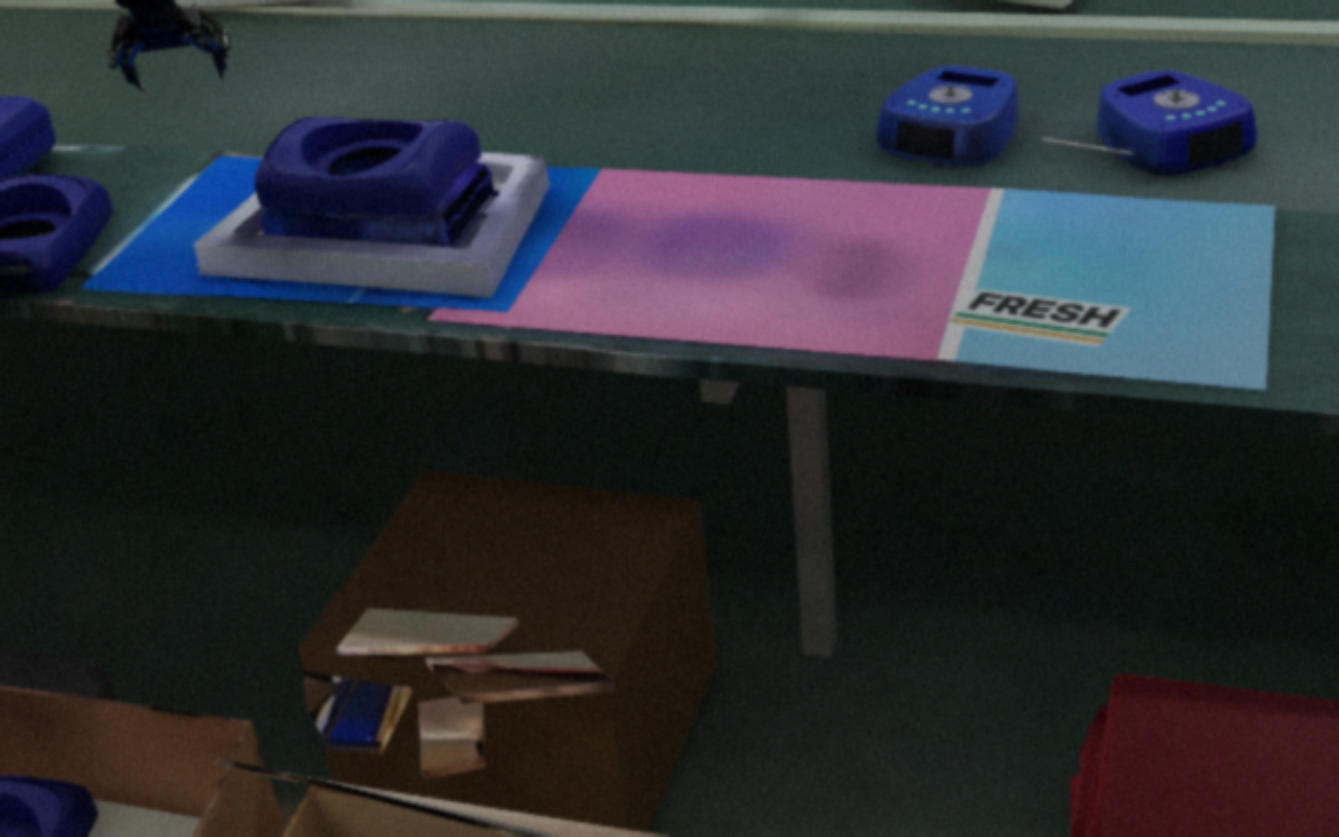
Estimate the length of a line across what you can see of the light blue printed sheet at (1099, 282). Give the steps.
Physical size ≈ 30.2 cm
Edges: (964, 271), (1269, 298)
Size in pixels = √((1269 − 964)² + (298 − 271)²) = 306 px
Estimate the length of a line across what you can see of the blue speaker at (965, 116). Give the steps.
Physical size ≈ 16.7 cm
Edges: (880, 109), (1016, 121)
Size in pixels = √((1016 − 880)² + (121 − 109)²) = 137 px
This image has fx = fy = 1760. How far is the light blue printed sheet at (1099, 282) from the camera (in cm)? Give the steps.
Depth = focal length × physical size ÷ size in pixels = 1760 × 30.2 ÷ 306 = 173.7 cm
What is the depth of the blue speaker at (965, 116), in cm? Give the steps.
Depth = focal length × physical size ÷ size in pixels = 1760 × 16.7 ÷ 137 = 214.5 cm
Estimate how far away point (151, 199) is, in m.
2.159
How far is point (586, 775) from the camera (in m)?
2.093
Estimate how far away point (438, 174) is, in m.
1.909
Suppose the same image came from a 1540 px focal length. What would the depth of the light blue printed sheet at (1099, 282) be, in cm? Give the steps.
Depth = focal length × physical size ÷ size in pixels = 1540 × 30.2 ÷ 306 = 152.0 cm
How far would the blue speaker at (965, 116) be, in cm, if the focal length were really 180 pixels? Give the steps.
Depth = focal length × physical size ÷ size in pixels = 180 × 16.7 ÷ 137 = 21.9 cm
